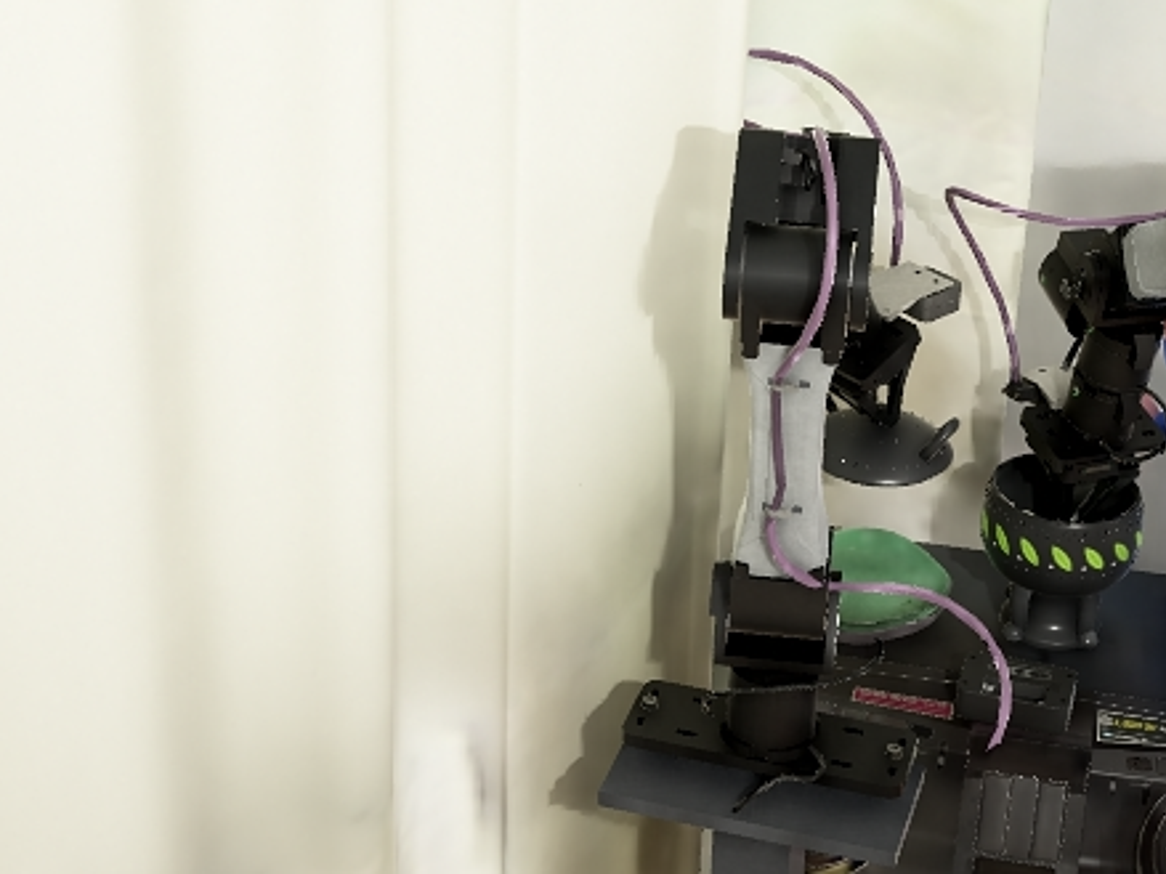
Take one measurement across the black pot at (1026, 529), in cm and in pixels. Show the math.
Physical size ≈ 11.7 cm
Edge pixels: (983, 537), (1125, 575)
Size in pixels = √((1125 − 983)² + (575 − 537)²) = 147 px
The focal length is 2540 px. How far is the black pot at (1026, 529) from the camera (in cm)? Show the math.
Distance from the camera = focal length × physical size / size in pixels = 2540 × 11.7 / 147 = 202.2 cm
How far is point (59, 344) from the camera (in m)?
1.433
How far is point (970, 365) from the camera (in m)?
2.163
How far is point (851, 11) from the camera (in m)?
2.071
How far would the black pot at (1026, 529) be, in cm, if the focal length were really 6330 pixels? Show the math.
Distance from the camera = focal length × physical size / size in pixels = 6330 × 11.7 / 147 = 503.8 cm
